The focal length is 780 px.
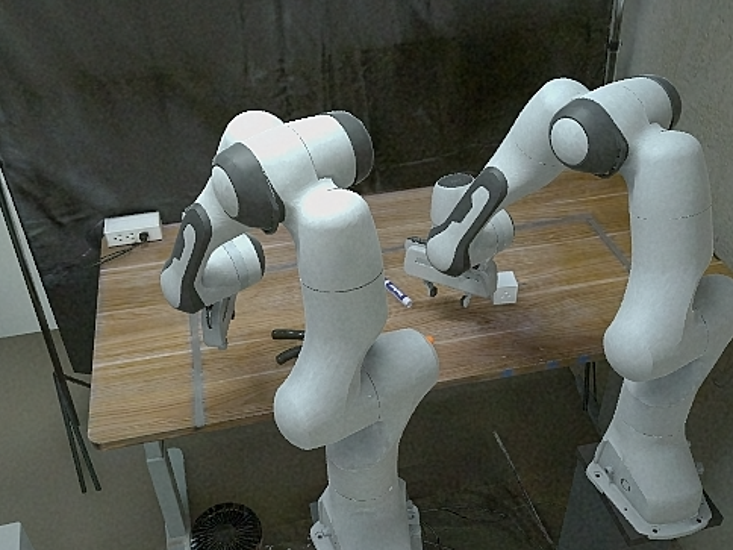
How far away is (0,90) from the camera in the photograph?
5.690 feet

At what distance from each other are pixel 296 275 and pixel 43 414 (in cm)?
136.3

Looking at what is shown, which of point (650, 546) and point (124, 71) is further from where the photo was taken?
point (124, 71)

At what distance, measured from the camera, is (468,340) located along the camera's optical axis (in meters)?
1.698

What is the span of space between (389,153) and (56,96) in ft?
2.757

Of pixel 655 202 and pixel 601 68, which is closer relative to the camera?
pixel 655 202

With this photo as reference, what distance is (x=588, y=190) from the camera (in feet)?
7.110

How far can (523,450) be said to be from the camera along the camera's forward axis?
100.45 inches

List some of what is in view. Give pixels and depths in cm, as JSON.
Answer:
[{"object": "white power outlet box", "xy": [150, 231], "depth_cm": 199.8}, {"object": "floor fan", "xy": [238, 537], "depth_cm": 221.9}]

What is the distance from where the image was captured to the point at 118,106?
1828 mm

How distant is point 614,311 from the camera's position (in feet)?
5.782

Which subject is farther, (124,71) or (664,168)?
(124,71)

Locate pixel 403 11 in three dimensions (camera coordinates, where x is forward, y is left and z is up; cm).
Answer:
(190.8, -8.9, 63.5)

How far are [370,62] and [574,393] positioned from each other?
1.432 metres

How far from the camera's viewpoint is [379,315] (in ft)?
3.335

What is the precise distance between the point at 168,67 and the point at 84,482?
4.470 feet

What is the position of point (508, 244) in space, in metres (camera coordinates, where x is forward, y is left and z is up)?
(1.485, -0.268, 0.057)

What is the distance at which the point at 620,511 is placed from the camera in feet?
4.342
